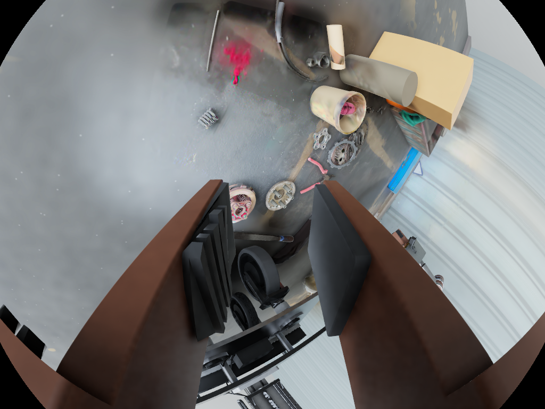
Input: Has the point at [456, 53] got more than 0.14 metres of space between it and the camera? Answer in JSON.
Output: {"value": true}
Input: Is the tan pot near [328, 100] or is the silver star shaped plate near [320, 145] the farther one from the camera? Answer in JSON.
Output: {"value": "silver star shaped plate"}
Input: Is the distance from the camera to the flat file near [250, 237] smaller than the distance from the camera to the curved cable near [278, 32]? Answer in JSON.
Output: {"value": false}
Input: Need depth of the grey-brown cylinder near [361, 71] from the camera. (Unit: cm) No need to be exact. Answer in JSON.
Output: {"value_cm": 41}
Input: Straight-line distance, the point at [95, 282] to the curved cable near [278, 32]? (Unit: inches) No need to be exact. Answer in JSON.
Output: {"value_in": 29}
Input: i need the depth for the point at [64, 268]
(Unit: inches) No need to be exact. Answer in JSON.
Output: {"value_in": 13}
